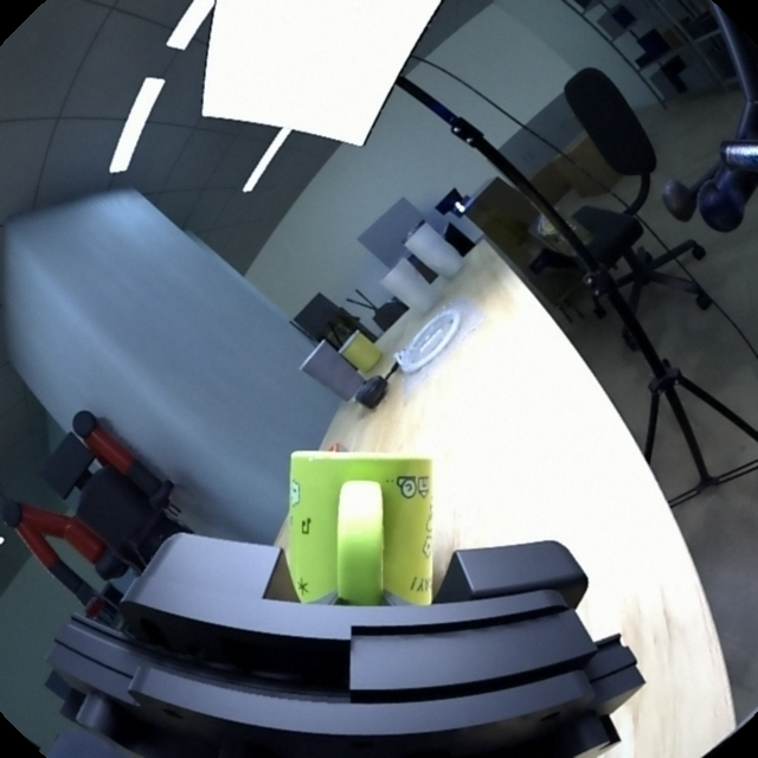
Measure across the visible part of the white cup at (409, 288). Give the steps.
Actual span ~ 7.6 cm
Opposite edges: (399, 299), (422, 276)
Span in pixels = sqrt((422 - 399)**2 + (299 - 276)**2) = 33 px
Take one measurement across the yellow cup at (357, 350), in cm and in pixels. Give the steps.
Actual span ~ 8.9 cm
Opposite edges: (347, 341), (375, 365)
Span in pixels = sqrt((375 - 347)**2 + (365 - 341)**2) = 37 px
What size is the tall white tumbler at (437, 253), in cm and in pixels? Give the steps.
Actual span ~ 15.5 cm
Opposite edges: (412, 230), (457, 272)
Span in pixels = sqrt((457 - 412)**2 + (272 - 230)**2) = 62 px
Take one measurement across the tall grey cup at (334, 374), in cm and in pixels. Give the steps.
Actual span ~ 7.2 cm
Opposite edges: (325, 387), (345, 360)
Span in pixels = sqrt((345 - 325)**2 + (387 - 360)**2) = 34 px
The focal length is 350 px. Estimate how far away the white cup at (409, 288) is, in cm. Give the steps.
Distance from the camera = focal length * actual span / span in pixels = 350 * 7.6 / 33 = 80.6 cm
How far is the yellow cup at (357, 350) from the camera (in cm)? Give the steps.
Distance from the camera = focal length * actual span / span in pixels = 350 * 8.9 / 37 = 84.2 cm
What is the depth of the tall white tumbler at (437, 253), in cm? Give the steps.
Distance from the camera = focal length * actual span / span in pixels = 350 * 15.5 / 62 = 87.5 cm
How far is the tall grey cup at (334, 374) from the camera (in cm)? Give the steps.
Distance from the camera = focal length * actual span / span in pixels = 350 * 7.2 / 34 = 74.1 cm
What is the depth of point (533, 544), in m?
0.047
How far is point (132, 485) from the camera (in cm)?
134.2
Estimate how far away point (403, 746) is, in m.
0.021
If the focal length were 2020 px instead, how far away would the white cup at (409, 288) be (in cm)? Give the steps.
Distance from the camera = focal length * actual span / span in pixels = 2020 * 7.6 / 33 = 465.2 cm
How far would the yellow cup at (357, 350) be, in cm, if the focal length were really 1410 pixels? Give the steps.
Distance from the camera = focal length * actual span / span in pixels = 1410 * 8.9 / 37 = 339.2 cm
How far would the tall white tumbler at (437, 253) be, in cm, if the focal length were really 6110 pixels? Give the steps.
Distance from the camera = focal length * actual span / span in pixels = 6110 * 15.5 / 62 = 1527.5 cm
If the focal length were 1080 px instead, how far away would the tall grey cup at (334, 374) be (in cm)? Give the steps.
Distance from the camera = focal length * actual span / span in pixels = 1080 * 7.2 / 34 = 228.7 cm
